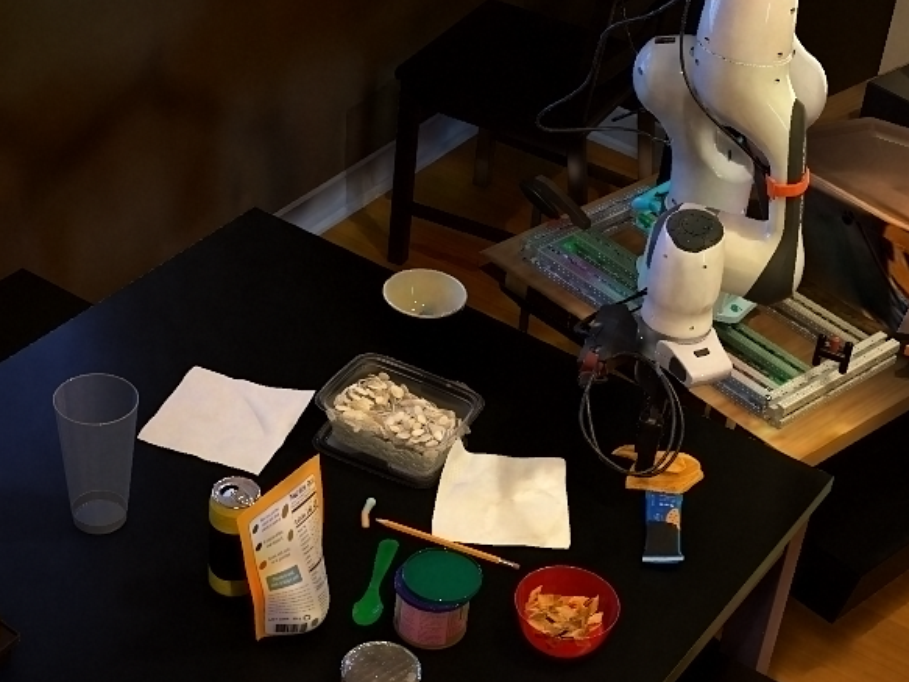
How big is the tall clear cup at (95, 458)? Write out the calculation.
Actual size ≈ 18.9 cm
Endpoints: (95, 372), (95, 533)
Apparent size = 533 − 372 = 161 px
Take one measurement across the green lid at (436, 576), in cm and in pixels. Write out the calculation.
Actual size ≈ 8.8 cm
Endpoints: (402, 576), (481, 576)
Apparent size = 481 − 402 = 79 px
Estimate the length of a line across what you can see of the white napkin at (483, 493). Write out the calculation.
Actual size ≈ 16.1 cm
Endpoints: (438, 486), (567, 508)
Apparent size = √((567 − 438)² + (508 − 486)²) = 131 px
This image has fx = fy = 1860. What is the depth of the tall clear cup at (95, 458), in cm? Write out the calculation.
Distance from the camera = focal length × actual size / apparent size = 1860 × 18.9 / 161 = 218.3 cm
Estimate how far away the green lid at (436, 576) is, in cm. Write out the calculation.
Distance from the camera = focal length × actual size / apparent size = 1860 × 8.8 / 79 = 207.2 cm
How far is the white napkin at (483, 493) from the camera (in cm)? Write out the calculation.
Distance from the camera = focal length × actual size / apparent size = 1860 × 16.1 / 131 = 228.6 cm
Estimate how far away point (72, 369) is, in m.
2.40
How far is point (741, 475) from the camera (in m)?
2.38
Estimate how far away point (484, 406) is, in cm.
243.8
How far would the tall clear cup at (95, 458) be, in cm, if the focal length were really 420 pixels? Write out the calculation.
Distance from the camera = focal length × actual size / apparent size = 420 × 18.9 / 161 = 49.3 cm
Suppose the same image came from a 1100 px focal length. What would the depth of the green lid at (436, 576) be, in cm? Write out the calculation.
Distance from the camera = focal length × actual size / apparent size = 1100 × 8.8 / 79 = 122.5 cm
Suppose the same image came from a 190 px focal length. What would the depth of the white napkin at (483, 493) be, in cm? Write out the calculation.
Distance from the camera = focal length × actual size / apparent size = 190 × 16.1 / 131 = 23.4 cm
